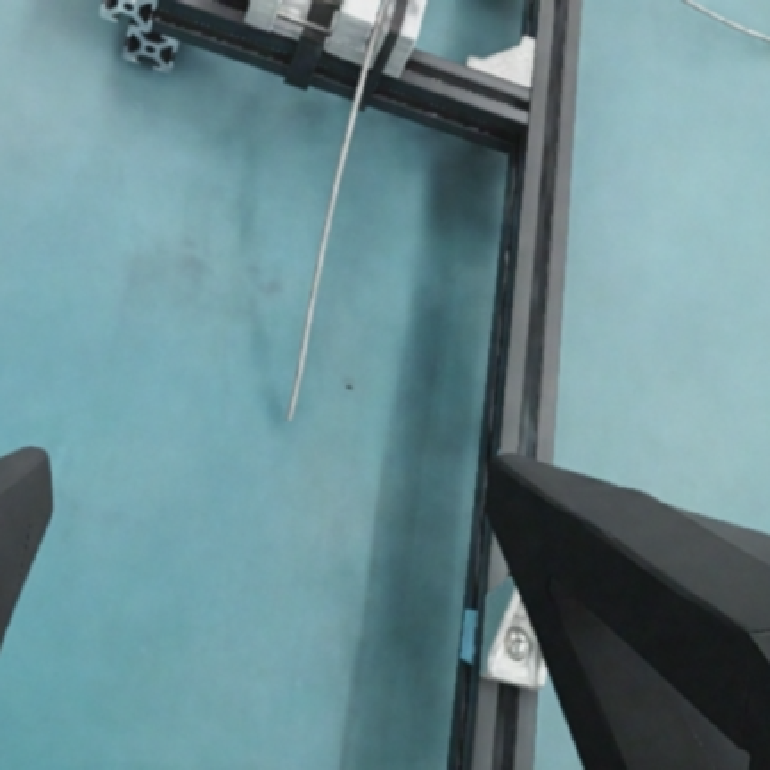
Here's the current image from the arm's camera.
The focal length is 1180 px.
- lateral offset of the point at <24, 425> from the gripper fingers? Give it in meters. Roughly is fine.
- Left by 0.08 meters.
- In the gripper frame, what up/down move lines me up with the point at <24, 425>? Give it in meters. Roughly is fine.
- Down by 0.12 meters.
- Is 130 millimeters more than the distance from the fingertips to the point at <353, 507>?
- No.
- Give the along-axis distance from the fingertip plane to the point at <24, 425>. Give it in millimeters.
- 199 millimeters.
